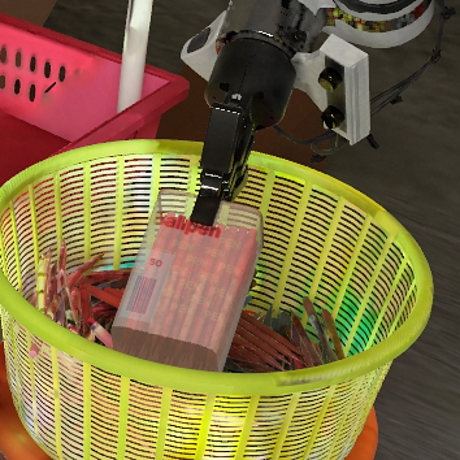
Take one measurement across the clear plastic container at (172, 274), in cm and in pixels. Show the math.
Physical size ≈ 10.6 cm
Edges: (133, 262), (245, 298)
Apparent size = √((245 − 133)² + (298 − 262)²) = 118 px
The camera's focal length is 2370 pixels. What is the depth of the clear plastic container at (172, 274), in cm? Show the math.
Distance = focal length × physical size / apparent size = 2370 × 10.6 / 118 = 212.9 cm
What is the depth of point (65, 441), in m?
2.13
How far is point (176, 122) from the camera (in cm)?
299.2
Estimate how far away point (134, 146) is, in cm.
229.6
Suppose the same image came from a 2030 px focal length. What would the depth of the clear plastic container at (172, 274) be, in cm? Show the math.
Distance = focal length × physical size / apparent size = 2030 × 10.6 / 118 = 182.4 cm
